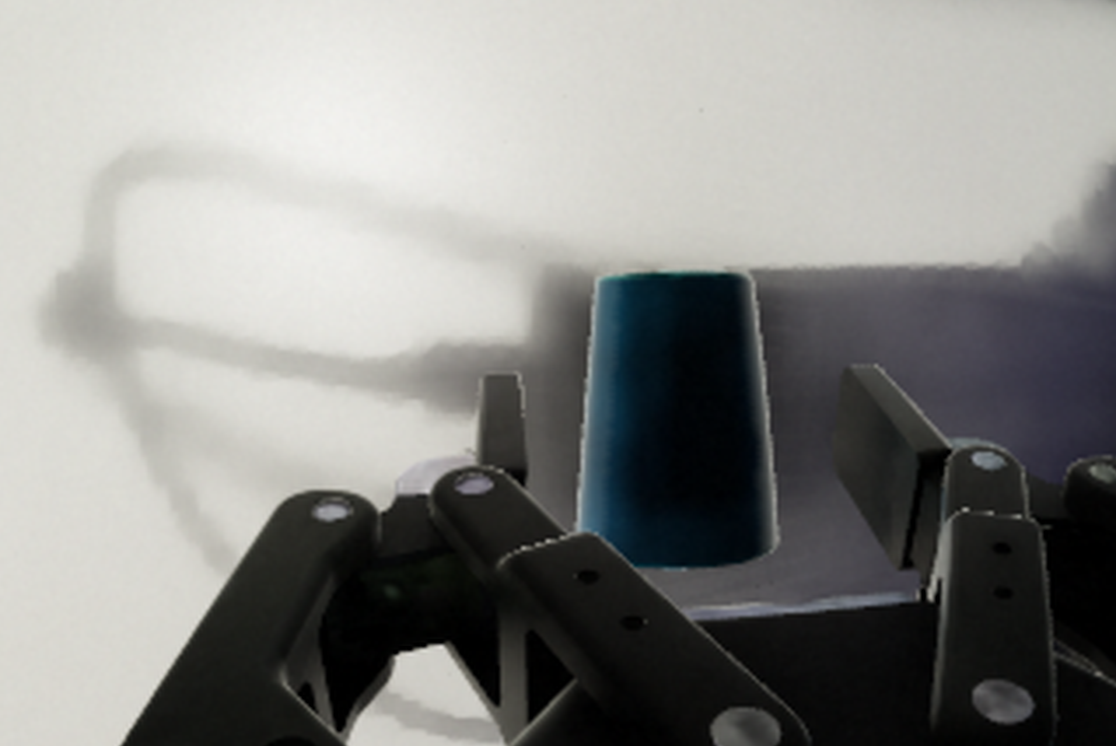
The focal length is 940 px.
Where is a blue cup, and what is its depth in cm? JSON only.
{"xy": [711, 436], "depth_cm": 16.4}
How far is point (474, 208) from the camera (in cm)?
19.5
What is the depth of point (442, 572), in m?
0.119
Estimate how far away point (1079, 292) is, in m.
0.199
